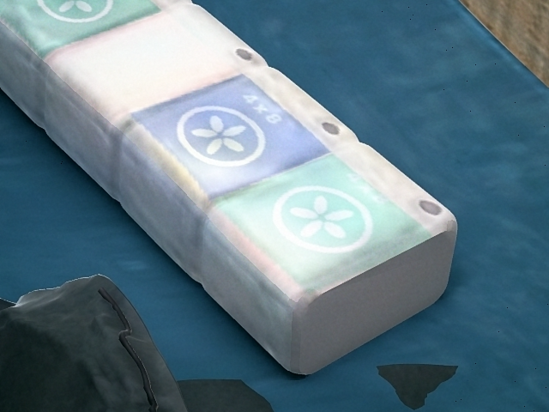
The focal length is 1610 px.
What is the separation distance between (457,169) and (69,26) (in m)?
0.169

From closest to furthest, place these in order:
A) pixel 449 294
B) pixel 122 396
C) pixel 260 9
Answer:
pixel 122 396, pixel 449 294, pixel 260 9

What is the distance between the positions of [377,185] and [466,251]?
0.057 metres

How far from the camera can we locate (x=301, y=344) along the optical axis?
560 mm

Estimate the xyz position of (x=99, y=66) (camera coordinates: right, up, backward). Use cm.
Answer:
(-6.9, 5.5, -63.7)

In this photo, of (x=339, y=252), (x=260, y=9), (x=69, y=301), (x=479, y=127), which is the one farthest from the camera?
(x=260, y=9)

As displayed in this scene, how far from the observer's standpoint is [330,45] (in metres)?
0.722

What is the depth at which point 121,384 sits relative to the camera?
18.64 inches

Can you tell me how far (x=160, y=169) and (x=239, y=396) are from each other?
0.304 feet

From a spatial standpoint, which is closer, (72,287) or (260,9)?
(72,287)

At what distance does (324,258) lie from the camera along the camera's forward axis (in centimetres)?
56.0

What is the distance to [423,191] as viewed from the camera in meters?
0.590

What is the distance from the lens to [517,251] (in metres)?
0.626

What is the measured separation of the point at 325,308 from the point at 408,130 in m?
0.144

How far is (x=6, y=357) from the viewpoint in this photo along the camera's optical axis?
0.494 metres

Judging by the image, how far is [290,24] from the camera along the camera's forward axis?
0.733 m

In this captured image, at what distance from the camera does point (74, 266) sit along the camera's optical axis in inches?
24.03

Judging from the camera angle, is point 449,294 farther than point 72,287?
Yes

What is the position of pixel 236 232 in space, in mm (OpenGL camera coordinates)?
(-14, -9, -570)

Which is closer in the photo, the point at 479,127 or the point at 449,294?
the point at 449,294

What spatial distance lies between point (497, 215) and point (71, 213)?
0.554 ft

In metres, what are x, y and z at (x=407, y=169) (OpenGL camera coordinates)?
(0.055, 0.015, -0.660)

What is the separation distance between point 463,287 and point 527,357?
0.040 m
